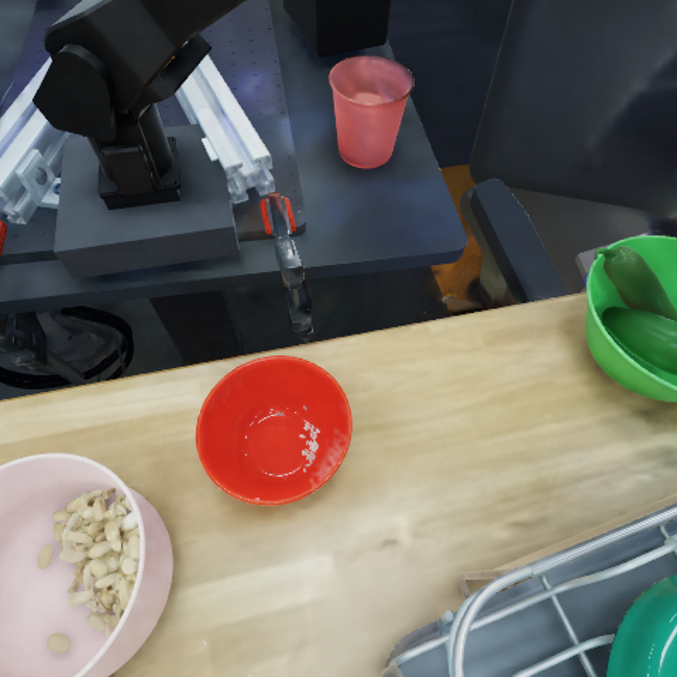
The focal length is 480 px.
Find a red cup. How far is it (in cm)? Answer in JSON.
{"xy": [371, 143], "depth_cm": 47.3}
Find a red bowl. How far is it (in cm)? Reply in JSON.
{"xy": [263, 444], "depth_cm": 37.8}
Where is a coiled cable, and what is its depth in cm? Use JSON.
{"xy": [126, 330], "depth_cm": 55.0}
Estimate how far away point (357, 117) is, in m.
0.448
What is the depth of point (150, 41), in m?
0.278
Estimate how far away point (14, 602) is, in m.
0.314
